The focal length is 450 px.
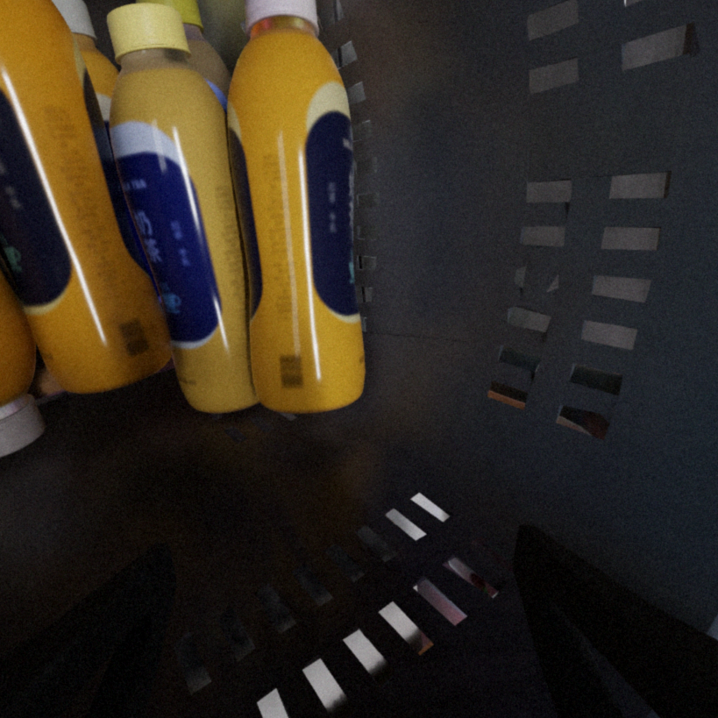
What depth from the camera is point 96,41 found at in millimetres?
259

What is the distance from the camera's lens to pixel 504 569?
0.177 metres

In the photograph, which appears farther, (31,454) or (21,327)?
(31,454)

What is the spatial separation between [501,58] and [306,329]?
0.485 ft

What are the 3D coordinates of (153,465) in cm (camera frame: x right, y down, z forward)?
(-11.6, 6.0, 24.5)

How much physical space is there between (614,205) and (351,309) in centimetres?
12.8

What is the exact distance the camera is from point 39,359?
0.834 ft

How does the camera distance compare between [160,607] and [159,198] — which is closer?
[160,607]

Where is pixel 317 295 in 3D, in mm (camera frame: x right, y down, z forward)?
(-22, -33, 235)

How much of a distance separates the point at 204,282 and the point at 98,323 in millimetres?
60

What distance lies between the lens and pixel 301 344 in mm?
236

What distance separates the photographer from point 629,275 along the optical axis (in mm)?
185

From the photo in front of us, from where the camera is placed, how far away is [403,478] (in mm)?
226

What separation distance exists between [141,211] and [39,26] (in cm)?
8.4

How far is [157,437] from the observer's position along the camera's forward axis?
0.269 meters

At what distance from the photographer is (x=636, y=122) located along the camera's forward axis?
6.72 inches
